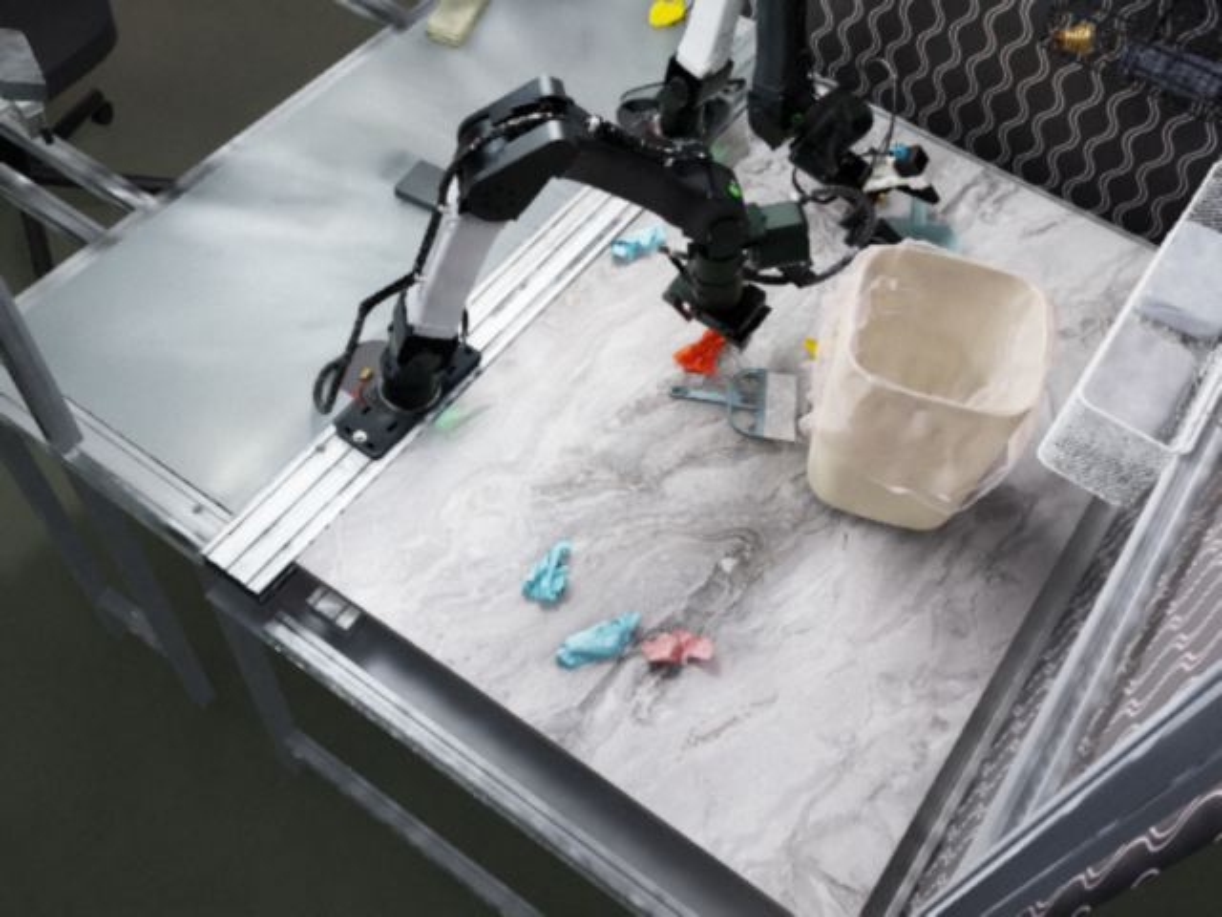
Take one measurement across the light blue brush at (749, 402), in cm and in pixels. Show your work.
Real span ~ 15.0 cm
Edge pixels: (676, 399), (795, 405)
Apparent span = sqrt((795 - 676)**2 + (405 - 399)**2) = 119 px
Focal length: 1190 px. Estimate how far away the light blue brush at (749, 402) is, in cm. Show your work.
Distance = focal length * real span / apparent span = 1190 * 15.0 / 119 = 150.0 cm
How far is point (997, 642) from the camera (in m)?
1.33
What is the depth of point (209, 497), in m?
1.41
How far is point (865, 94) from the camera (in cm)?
189.2
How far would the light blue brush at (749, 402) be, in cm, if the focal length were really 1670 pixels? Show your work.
Distance = focal length * real span / apparent span = 1670 * 15.0 / 119 = 210.5 cm
